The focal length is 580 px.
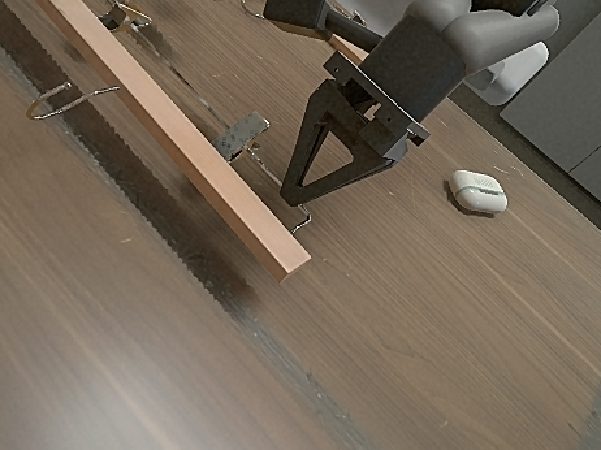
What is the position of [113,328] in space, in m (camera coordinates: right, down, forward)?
(-0.112, 0.062, 0.342)

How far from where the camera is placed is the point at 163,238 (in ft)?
1.307

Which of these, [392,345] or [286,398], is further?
[392,345]

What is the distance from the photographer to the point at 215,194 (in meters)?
0.375

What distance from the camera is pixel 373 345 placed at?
435 mm

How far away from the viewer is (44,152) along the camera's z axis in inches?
15.41

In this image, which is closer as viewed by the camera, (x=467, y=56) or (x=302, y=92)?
(x=467, y=56)

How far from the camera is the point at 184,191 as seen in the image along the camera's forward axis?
43.3cm

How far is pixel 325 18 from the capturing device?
0.397 m

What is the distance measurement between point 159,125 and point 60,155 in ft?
0.259

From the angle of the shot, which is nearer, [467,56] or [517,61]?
[467,56]

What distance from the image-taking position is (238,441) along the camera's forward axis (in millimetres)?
340

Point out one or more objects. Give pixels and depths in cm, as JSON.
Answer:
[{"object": "white case", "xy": [474, 197], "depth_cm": 58.7}]

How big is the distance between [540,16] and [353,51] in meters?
0.313

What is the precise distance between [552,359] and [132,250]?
0.368 m

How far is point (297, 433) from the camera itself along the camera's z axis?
0.362 m

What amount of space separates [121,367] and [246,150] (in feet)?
0.591

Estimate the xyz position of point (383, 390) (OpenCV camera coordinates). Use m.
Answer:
(0.056, 0.114, 0.414)
